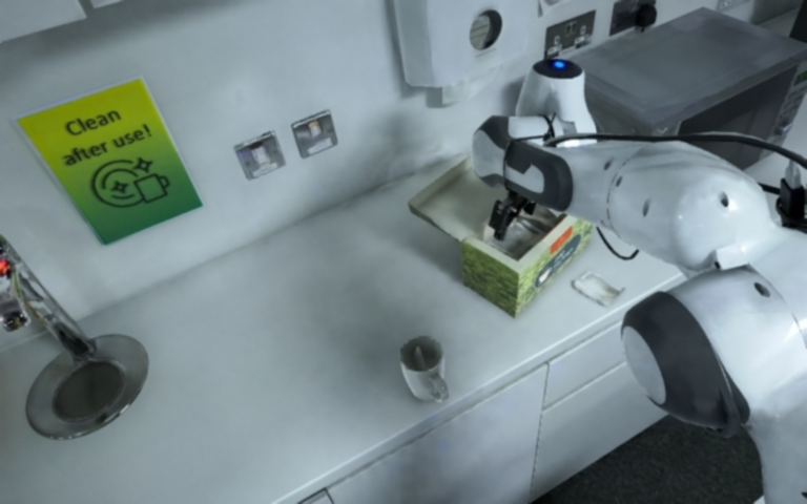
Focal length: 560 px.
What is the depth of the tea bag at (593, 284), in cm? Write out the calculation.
Real span ≈ 7.4 cm
Endpoints: (580, 278), (616, 297)
Apparent span = √((616 − 580)² + (297 − 278)²) = 41 px
Depth = focal length × real span ÷ apparent span = 560 × 7.4 ÷ 41 = 101.1 cm
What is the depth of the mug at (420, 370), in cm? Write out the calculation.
Real span ≈ 6.5 cm
Endpoints: (403, 373), (444, 366)
Apparent span = √((444 − 403)² + (373 − 366)²) = 42 px
Depth = focal length × real span ÷ apparent span = 560 × 6.5 ÷ 42 = 86.7 cm
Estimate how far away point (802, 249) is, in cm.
44.0
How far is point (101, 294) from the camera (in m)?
1.16
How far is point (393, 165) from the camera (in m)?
1.33
